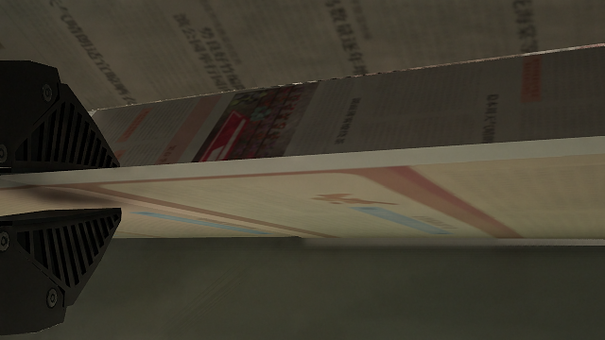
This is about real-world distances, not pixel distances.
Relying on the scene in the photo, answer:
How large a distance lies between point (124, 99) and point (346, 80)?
17.6cm

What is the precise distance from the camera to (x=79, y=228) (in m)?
0.177

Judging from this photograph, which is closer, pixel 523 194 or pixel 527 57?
pixel 523 194

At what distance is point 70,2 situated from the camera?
0.917ft

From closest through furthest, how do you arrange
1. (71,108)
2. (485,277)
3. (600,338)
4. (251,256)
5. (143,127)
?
(71,108) < (600,338) < (485,277) < (251,256) < (143,127)

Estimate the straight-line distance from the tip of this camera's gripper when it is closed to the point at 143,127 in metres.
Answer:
0.299

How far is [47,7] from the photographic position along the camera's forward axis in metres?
0.286

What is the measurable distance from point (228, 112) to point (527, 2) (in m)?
0.284

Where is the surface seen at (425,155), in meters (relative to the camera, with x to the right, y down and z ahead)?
(0.023, -0.003, 0.110)

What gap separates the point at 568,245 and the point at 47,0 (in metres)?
0.269

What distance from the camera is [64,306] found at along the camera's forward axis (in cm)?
16.4

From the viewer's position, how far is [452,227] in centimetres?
23.7

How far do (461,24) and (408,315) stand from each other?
0.424ft

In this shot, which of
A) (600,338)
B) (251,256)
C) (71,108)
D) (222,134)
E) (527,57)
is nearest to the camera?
(71,108)

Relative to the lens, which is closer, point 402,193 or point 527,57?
point 402,193

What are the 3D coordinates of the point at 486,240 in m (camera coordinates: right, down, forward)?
(0.089, 0.034, 0.285)

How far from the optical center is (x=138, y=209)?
0.717ft

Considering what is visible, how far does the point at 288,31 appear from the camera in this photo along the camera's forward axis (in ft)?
0.852

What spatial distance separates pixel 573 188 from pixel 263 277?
0.671 ft

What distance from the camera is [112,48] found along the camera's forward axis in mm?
297

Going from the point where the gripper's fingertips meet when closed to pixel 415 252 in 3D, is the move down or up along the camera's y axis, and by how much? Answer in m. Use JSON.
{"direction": "down", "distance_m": 0.033}

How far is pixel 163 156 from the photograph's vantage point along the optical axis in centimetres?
44.7

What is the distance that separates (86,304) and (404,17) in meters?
0.246

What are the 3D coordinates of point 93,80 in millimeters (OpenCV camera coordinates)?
(-113, -48, 320)

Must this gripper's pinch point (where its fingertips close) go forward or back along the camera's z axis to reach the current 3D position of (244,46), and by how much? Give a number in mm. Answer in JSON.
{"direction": "forward", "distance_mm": 69}

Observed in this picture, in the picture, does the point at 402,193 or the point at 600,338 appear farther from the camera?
the point at 600,338

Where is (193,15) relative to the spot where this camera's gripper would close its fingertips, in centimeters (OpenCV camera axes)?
(2.7, -7.8, 6.2)
